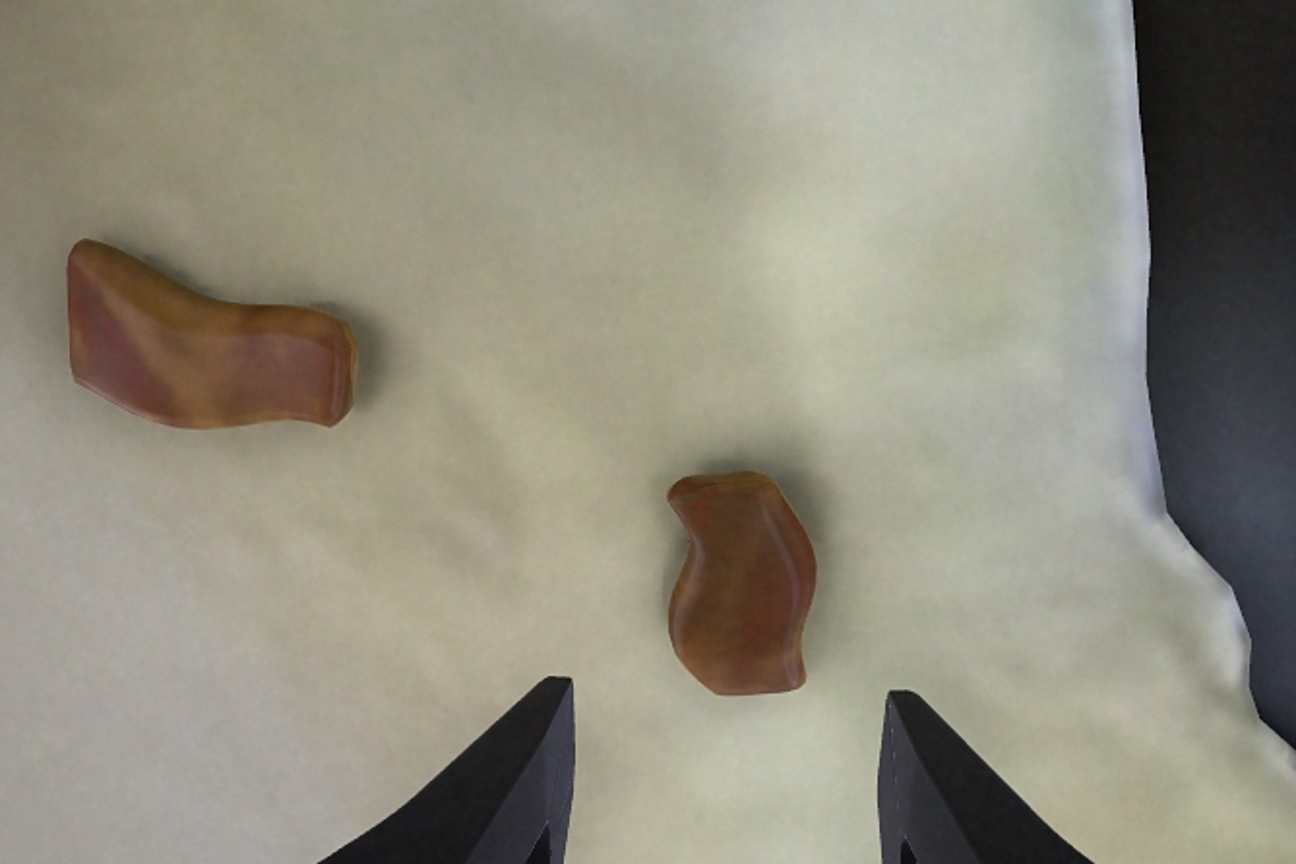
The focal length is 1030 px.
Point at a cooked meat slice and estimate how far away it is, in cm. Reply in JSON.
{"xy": [764, 543], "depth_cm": 11.7}
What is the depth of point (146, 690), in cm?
13.5
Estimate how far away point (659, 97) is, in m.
0.105
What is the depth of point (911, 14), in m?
0.101
